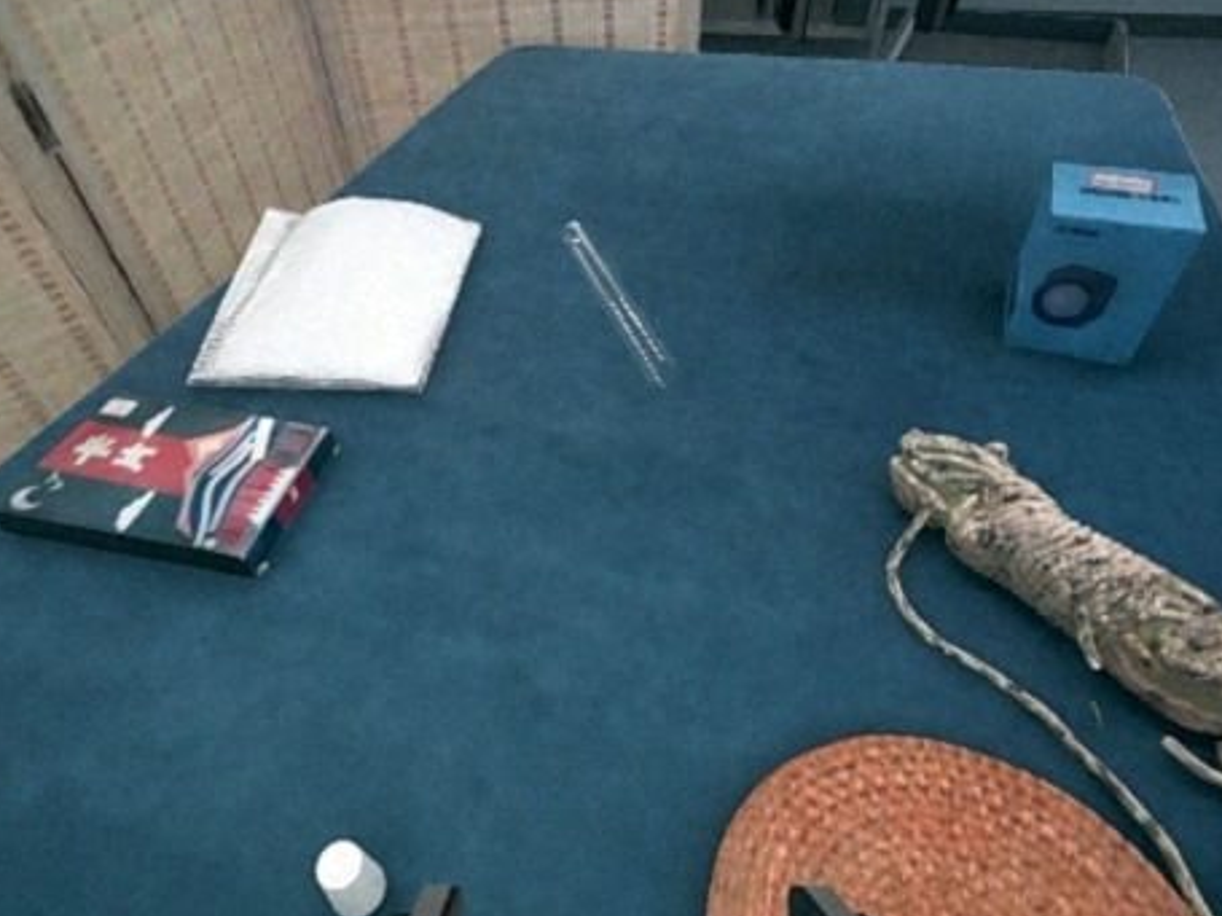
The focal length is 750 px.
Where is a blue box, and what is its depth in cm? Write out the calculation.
Location: (1089, 243)
Edges: (1088, 359), (1122, 169)
Apparent size = sqrt((1122 - 1088)**2 + (359 - 169)**2) = 193 px
Physical size ~ 10.9 cm
Depth = focal length * physical size / apparent size = 750 * 10.9 / 193 = 42.4 cm
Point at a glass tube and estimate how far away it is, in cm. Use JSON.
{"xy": [586, 259], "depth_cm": 53.6}
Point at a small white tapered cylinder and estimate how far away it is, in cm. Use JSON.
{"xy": [366, 887], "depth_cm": 25.5}
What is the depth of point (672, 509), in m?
0.389
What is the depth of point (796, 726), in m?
0.303
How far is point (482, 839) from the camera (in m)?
0.280
